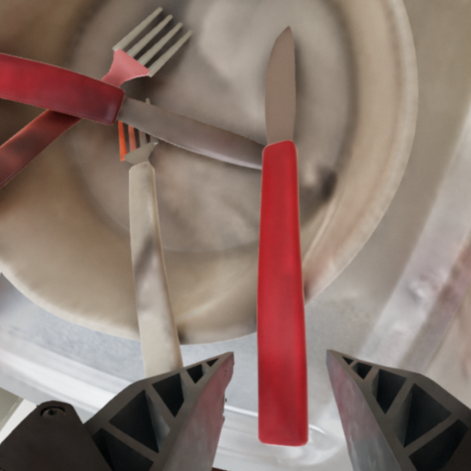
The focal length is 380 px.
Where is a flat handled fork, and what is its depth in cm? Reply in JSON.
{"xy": [151, 271], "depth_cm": 13.2}
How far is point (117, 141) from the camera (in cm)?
18.1
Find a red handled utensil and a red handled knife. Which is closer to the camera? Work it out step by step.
Red handled utensil: at (152, 119), depth ≈ 14.5 cm
Red handled knife: at (289, 382), depth ≈ 10.5 cm
Compare the depths: 10.5 < 14.5
Closer: red handled knife
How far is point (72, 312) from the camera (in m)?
0.129
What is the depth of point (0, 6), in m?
0.104
